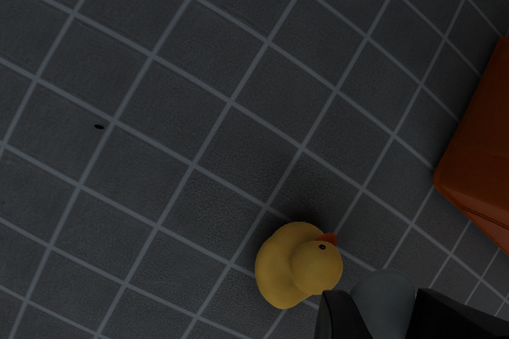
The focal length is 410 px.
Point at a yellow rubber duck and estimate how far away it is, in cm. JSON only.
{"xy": [304, 267], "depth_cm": 19.9}
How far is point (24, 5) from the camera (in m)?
0.178
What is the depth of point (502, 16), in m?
0.220
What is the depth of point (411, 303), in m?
0.111
